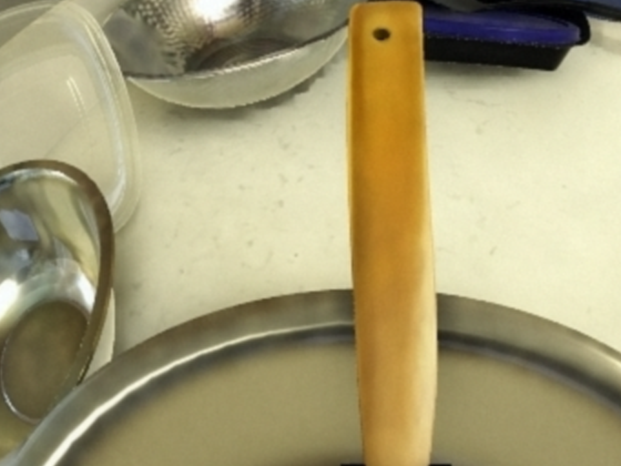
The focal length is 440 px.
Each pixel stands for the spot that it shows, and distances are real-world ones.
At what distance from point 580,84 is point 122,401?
1.404ft

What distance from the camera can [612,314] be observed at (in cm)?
21.9

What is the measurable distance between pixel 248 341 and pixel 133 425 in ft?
0.183

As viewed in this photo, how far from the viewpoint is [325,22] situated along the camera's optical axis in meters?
0.407

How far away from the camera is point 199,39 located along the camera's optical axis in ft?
1.430

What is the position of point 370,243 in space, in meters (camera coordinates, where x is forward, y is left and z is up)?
(0.132, -0.018, -0.003)

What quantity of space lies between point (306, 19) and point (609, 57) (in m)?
0.330

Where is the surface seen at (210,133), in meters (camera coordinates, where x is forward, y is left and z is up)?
(0.360, 0.085, 0.081)

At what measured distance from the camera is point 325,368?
0.157 m

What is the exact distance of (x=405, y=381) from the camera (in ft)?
0.399

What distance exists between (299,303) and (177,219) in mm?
186

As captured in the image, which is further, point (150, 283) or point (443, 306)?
point (150, 283)

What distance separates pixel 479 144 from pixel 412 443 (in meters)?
0.256

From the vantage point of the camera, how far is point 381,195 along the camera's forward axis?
0.442ft

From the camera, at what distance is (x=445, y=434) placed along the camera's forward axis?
171 mm

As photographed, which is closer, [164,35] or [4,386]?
[4,386]

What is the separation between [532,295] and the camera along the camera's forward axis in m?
0.237

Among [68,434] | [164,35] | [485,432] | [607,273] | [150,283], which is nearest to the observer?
[68,434]

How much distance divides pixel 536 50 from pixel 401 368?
1.130ft

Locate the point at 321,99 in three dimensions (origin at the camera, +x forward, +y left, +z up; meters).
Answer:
(0.368, -0.007, 0.114)

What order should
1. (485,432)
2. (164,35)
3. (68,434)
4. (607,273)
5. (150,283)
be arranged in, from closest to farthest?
(68,434), (485,432), (607,273), (150,283), (164,35)

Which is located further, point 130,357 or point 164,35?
point 164,35

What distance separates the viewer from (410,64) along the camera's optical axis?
144mm
